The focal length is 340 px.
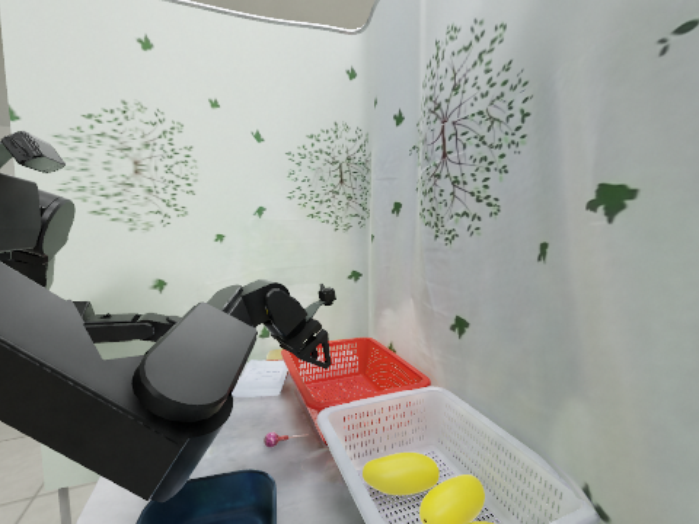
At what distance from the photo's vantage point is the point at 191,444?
295mm

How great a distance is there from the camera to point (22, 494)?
5.341ft

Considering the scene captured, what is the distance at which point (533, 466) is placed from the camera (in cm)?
45.3

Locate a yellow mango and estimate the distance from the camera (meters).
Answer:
(392, 476), 0.521 meters

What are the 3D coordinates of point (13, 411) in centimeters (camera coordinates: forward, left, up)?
(28.8, 25.8, -11.6)

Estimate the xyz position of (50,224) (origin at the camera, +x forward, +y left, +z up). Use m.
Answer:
(0.671, 0.539, 0.068)

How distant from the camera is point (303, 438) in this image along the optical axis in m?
0.705

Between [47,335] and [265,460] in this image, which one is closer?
[47,335]

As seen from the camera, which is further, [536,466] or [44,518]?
[44,518]

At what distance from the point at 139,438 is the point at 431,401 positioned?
52.3 cm

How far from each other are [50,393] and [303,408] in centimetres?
61.0

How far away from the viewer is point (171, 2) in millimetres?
992

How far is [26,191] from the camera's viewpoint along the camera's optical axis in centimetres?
60.7

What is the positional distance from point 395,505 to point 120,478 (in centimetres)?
39.5

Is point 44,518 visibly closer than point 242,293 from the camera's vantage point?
No

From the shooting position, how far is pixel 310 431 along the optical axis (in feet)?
2.392

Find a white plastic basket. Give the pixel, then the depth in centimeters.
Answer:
[370, 515], 37.8 centimeters

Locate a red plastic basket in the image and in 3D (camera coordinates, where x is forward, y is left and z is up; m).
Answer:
[366,344], at (0.997, -0.058, -0.240)

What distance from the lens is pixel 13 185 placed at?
570mm

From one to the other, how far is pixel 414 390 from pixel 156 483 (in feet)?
1.574
